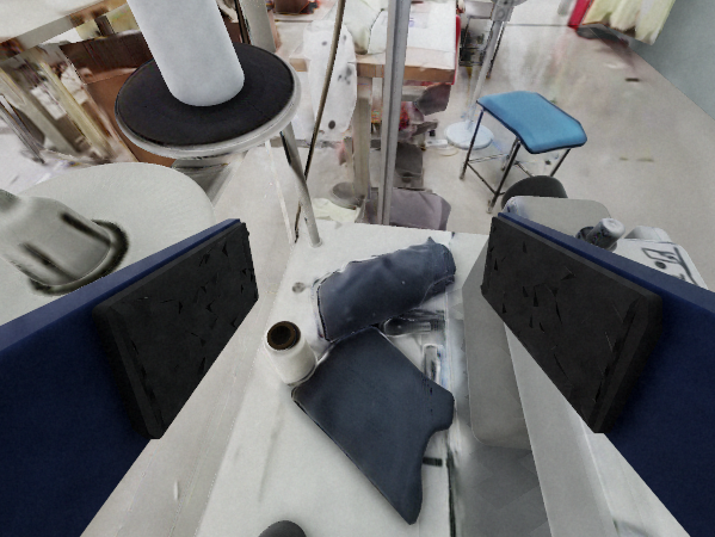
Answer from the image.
Query: Which one's nearer, the blue bench at (534, 118) or pixel (412, 375)?
Result: pixel (412, 375)
Query: From where the camera is, is the white thread cone at (195, 41) the more distant one compared to the long thin brown rod at (337, 29)? True or false?
Result: false
Query: Range to pixel (482, 519)?
Result: 29.2 centimeters
Query: Check whether the distance from the camera to pixel (304, 444) is below 80 centimeters. True or false?
Result: true
Query: What is the depth value of pixel (476, 264)?
Result: 38.3 centimeters
